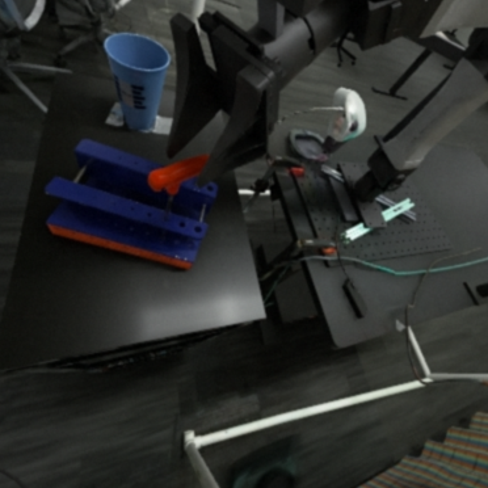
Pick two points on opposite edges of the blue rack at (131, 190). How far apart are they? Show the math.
Actual span ≈ 13.1 cm
Opposite edges: (111, 248), (143, 158)
Apparent span = √((143 − 111)² + (248 − 158)²) = 96 px
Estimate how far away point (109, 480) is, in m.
0.897
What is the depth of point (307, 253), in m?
0.559
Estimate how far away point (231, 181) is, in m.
0.502
